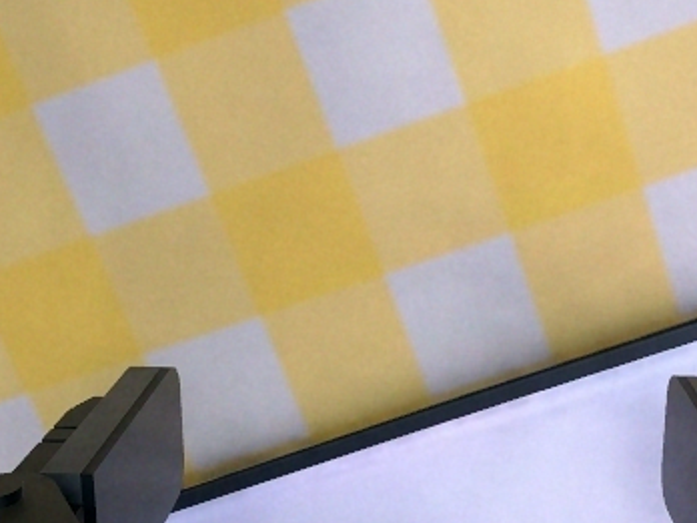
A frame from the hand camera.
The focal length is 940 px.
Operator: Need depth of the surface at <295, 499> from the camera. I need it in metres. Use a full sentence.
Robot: The surface at <295, 499> is at a depth of 0.203 meters.
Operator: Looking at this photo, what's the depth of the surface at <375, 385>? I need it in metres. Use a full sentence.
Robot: The range from the camera to the surface at <375, 385> is 0.200 meters.
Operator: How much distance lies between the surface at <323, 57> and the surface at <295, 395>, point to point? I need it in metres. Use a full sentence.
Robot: Measured in 3D, the distance from the surface at <323, 57> to the surface at <295, 395> is 0.072 meters.
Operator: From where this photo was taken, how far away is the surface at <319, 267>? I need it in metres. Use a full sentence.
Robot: The range from the camera to the surface at <319, 267> is 0.193 meters.
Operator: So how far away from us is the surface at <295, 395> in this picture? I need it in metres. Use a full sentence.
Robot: The camera sees the surface at <295, 395> at a depth of 0.202 meters.
